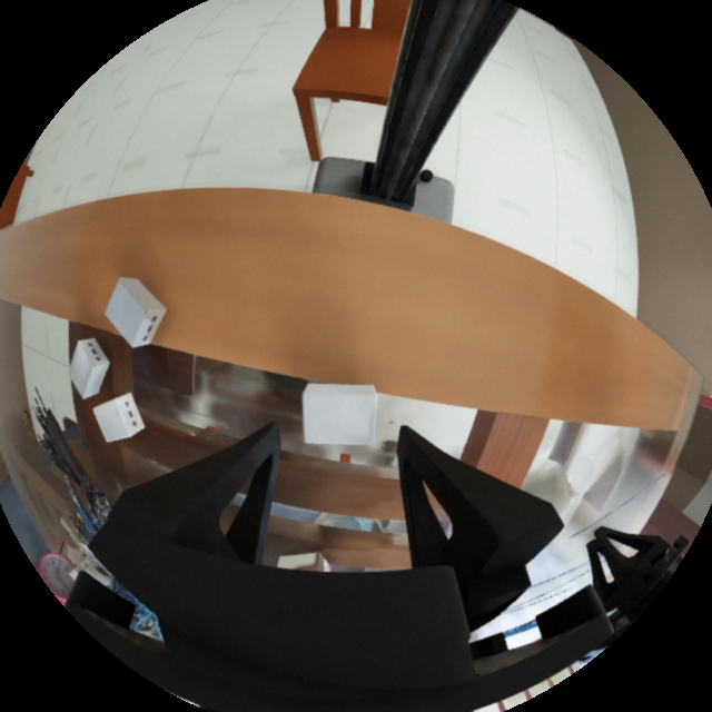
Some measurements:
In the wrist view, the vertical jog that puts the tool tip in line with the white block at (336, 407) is 1.2 cm up.
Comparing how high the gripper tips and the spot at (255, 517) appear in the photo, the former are higher.
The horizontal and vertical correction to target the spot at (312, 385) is 1.3 cm to the left and 1.5 cm up.
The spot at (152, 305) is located 11.7 cm from the end effector's fingertips.
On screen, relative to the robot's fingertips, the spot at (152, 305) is higher.
